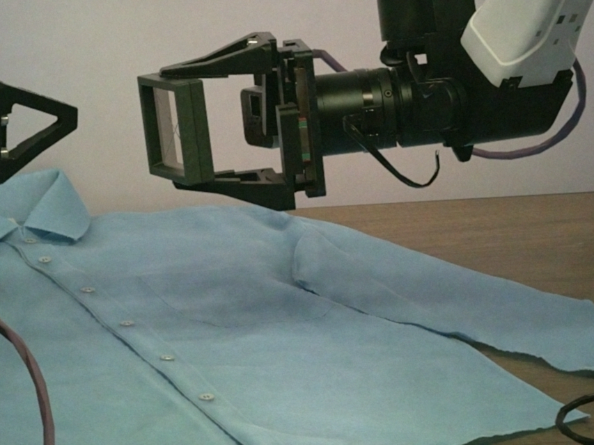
[request] depth from camera for the small black box at column 180, row 101
In m, please.
[reply] About 1.93 m
[request] The spot at pixel column 202, row 58 is how far from the camera? In m, please.
[reply] About 1.97 m
[request] closer one? the spot at pixel column 399, row 52 / the spot at pixel column 368, row 208
[reply] The spot at pixel column 399, row 52
